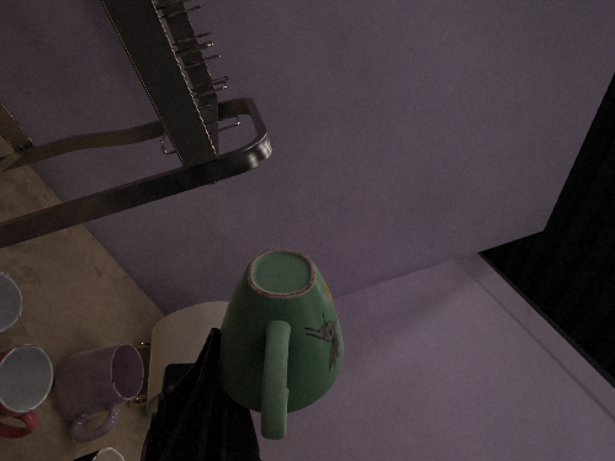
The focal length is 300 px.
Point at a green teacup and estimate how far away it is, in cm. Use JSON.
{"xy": [282, 292], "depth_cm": 16.1}
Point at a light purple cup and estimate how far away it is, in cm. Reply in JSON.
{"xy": [84, 392], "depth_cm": 44.6}
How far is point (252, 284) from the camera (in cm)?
16.4
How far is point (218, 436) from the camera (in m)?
0.184
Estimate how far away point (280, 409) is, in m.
0.132
